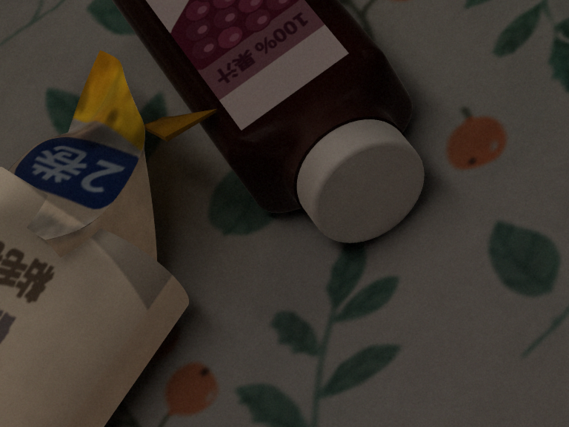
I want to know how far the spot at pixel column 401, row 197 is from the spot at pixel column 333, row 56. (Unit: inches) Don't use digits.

two inches

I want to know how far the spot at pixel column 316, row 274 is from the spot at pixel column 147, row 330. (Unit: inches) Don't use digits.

two inches

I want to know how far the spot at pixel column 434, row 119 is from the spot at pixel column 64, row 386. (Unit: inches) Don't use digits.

six inches

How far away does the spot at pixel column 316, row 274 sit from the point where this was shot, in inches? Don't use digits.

twenty-nine inches

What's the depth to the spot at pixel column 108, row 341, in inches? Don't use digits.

twenty-eight inches

